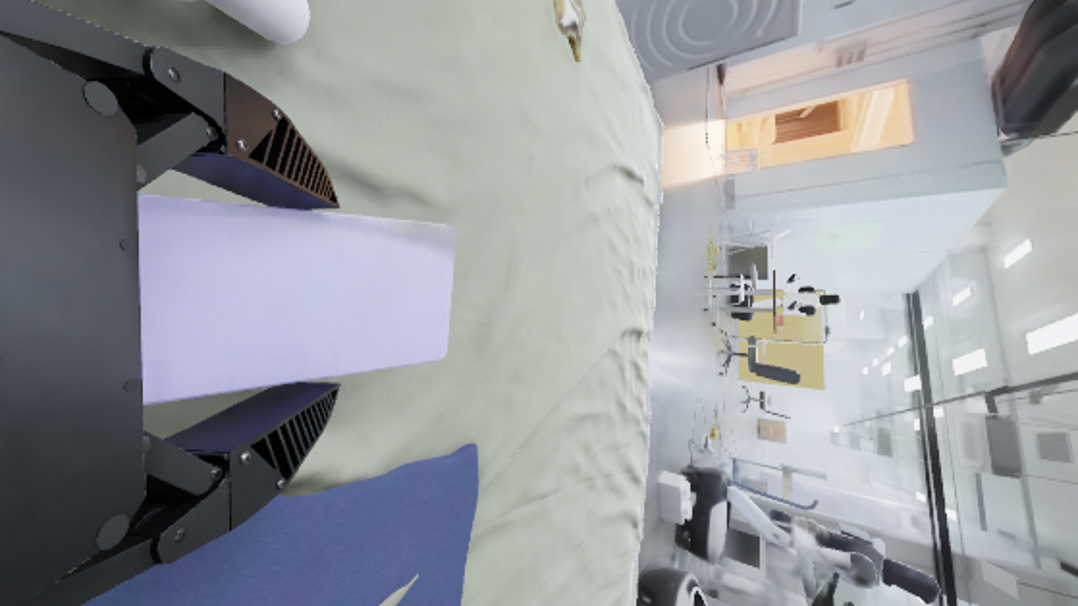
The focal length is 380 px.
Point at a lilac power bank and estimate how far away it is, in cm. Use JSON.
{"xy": [270, 294], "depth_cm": 14.7}
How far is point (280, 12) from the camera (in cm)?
19.3
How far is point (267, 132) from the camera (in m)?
0.119
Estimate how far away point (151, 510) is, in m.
0.091
